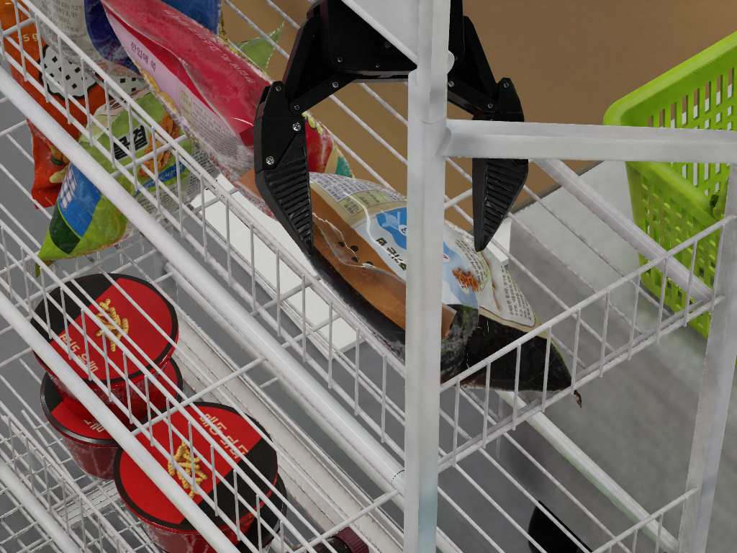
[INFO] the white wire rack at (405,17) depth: 129 cm
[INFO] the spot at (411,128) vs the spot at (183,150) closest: the spot at (411,128)
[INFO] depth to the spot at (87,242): 201 cm
